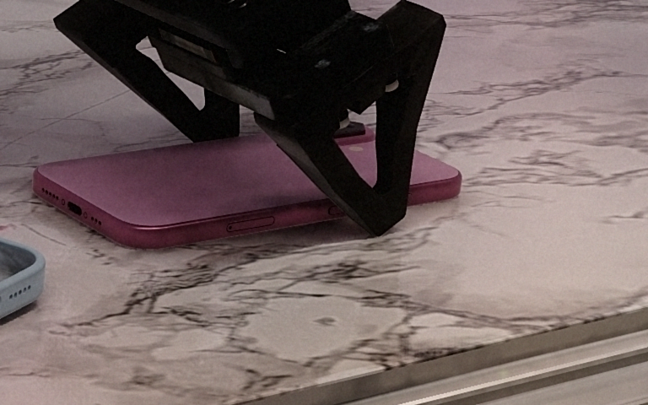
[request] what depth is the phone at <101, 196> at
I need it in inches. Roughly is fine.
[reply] 29 inches.
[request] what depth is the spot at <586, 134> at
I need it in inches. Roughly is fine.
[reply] 35 inches.
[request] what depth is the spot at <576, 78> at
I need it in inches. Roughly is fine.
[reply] 38 inches.
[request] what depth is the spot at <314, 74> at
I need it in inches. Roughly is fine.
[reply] 26 inches.
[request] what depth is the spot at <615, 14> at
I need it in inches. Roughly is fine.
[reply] 43 inches.
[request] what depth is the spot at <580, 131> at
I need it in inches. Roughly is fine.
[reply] 35 inches.
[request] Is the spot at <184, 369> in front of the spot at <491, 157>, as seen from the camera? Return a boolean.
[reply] True
